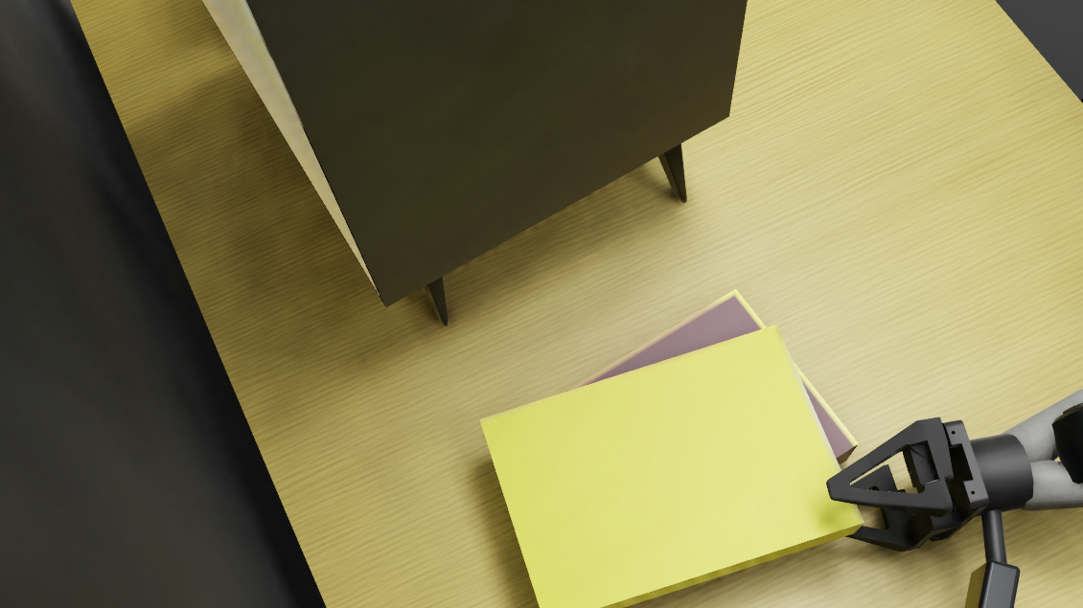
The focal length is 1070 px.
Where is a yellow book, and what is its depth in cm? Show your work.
Position in the image: (615, 512)
Opposite edges: (513, 525), (822, 426)
Size in the image = sqrt((822 - 513)**2 + (525 - 426)**2) = 324 px
Real size ~ 24.7 cm
Distance from the camera = focal length * real size / size in the image = 1070 * 24.7 / 324 = 81.6 cm
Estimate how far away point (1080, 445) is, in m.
0.75
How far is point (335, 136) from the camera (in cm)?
64.0
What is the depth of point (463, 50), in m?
0.63
